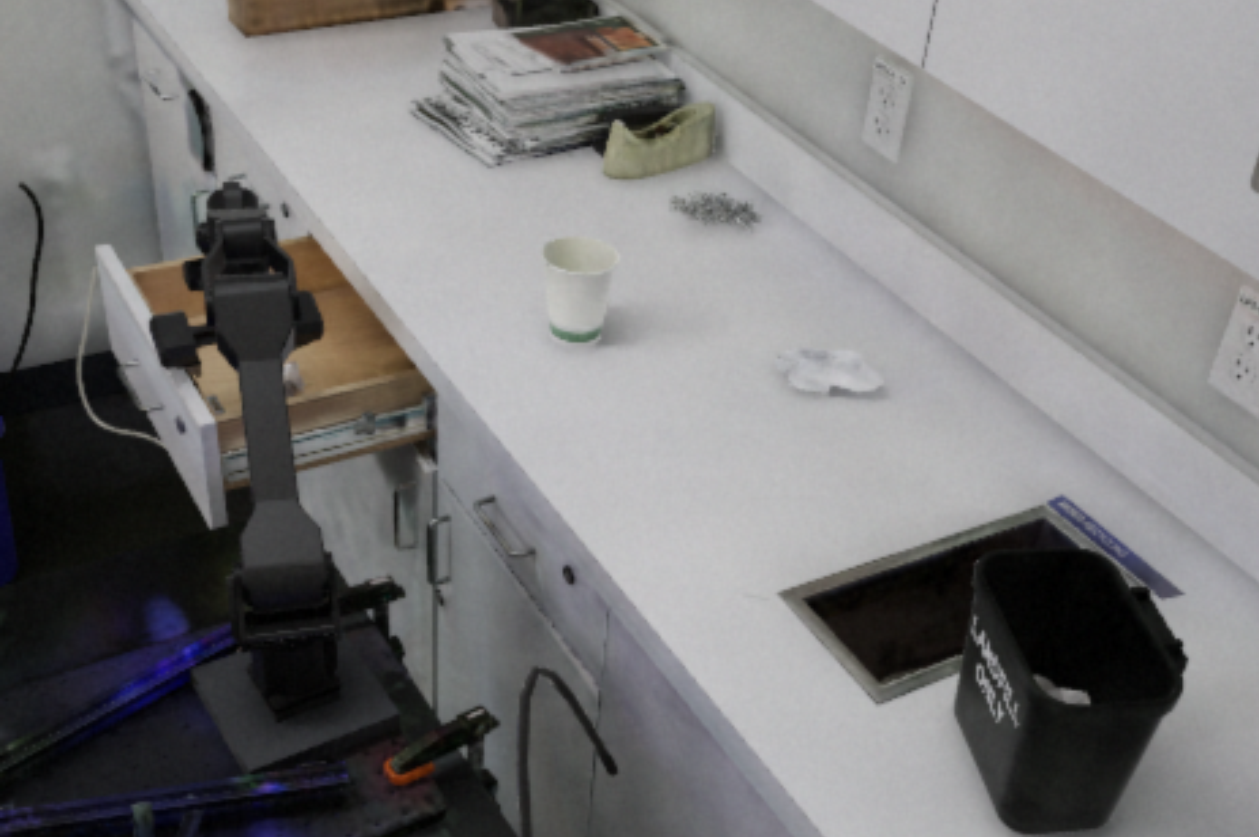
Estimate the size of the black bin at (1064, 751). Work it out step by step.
Real size ≈ 24.2 cm
Edges: (1048, 833), (1090, 550)
Size in the image = √((1090 − 1048)² + (833 − 550)²) = 286 px
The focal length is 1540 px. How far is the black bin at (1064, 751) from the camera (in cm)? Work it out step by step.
Depth = focal length × real size ÷ size in the image = 1540 × 24.2 ÷ 286 = 130.3 cm
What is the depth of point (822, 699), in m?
1.376
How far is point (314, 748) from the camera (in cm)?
133.5
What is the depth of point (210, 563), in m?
1.550
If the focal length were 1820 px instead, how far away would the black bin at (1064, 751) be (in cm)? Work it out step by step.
Depth = focal length × real size ÷ size in the image = 1820 × 24.2 ÷ 286 = 154.0 cm
